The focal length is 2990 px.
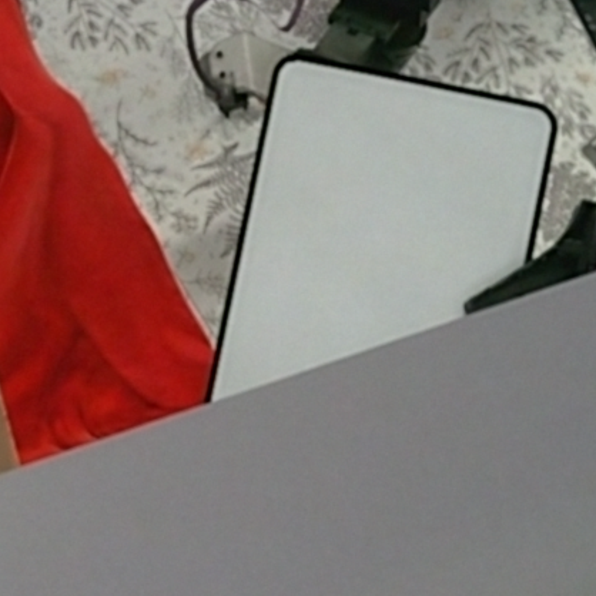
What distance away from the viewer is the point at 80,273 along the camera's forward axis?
7.710 ft

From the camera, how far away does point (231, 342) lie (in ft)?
7.132

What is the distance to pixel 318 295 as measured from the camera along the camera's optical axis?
85.80 inches

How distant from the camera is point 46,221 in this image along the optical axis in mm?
2312

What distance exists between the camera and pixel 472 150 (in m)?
2.194

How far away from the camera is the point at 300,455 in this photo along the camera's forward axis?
1.439 metres

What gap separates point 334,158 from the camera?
2.190 metres

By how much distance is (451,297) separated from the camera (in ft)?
7.159

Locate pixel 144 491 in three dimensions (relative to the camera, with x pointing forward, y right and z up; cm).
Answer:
(141.5, -7.3, -9.2)

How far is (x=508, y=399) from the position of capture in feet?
4.807
